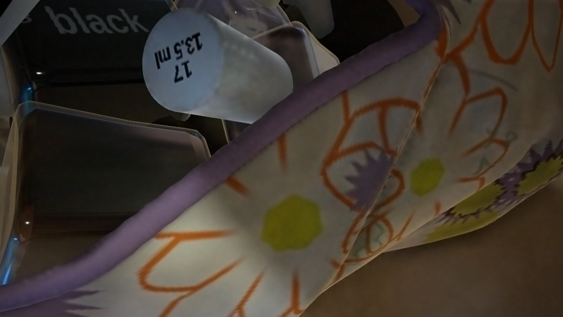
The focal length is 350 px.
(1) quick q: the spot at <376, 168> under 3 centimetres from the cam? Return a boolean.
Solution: False
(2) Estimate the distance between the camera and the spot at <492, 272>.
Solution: Approximately 13 centimetres
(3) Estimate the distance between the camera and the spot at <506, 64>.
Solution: Approximately 7 centimetres
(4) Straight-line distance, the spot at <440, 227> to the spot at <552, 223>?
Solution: Approximately 5 centimetres
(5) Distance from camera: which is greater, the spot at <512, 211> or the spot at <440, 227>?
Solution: The spot at <512, 211>
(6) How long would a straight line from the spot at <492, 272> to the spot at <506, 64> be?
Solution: Approximately 9 centimetres
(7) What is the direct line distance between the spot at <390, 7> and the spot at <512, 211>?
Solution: Approximately 9 centimetres
